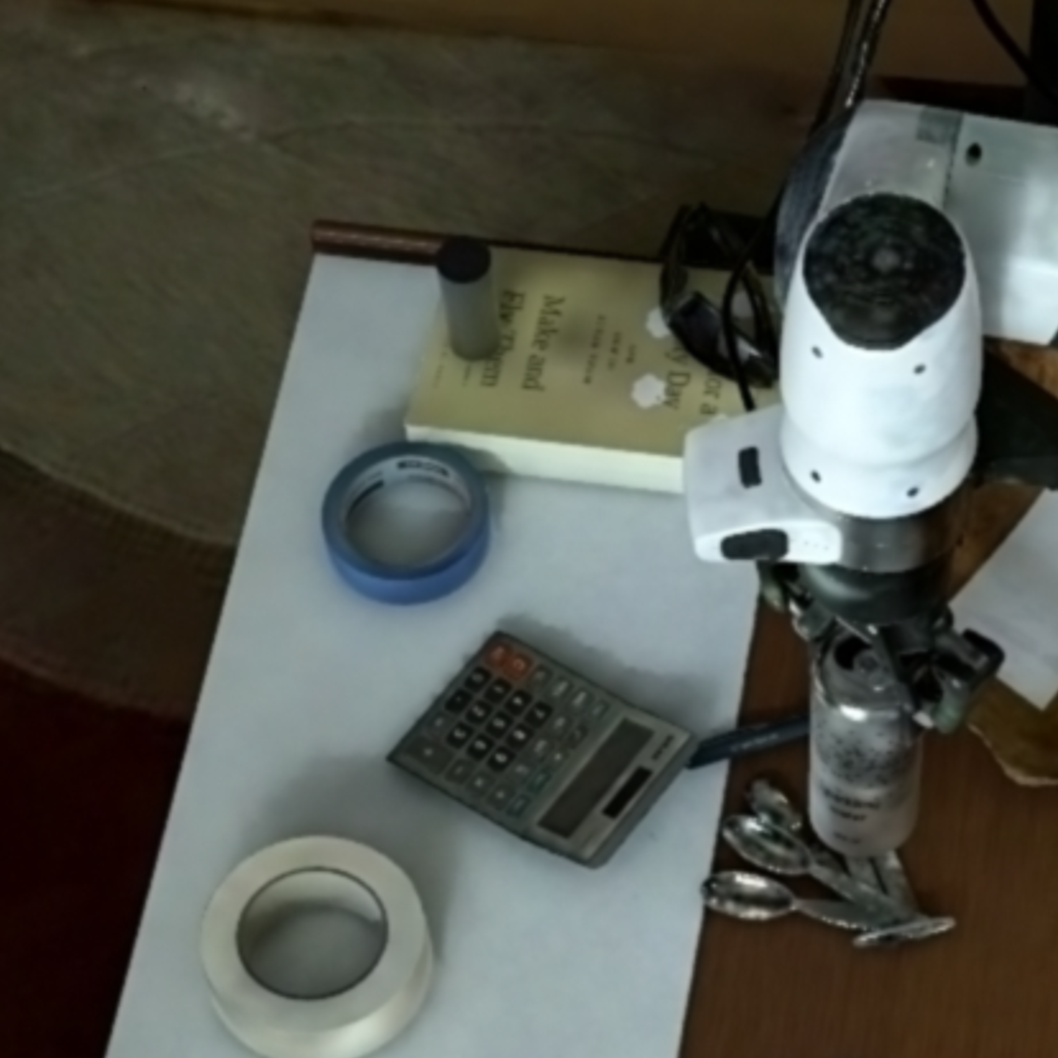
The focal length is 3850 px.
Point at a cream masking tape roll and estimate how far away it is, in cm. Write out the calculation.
Pixel: (282, 890)
Edges: (207, 978), (426, 923)
Span in the image = sqrt((426 - 207)^2 + (978 - 923)^2) = 226 px
True span ≈ 11.6 cm
Depth = focal length * true span / span in the image = 3850 * 11.6 / 226 = 197.6 cm
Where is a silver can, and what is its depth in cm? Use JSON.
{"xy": [854, 806], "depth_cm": 194.3}
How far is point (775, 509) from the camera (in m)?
1.714
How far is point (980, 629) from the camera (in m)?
2.116
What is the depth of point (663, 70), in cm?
287.6
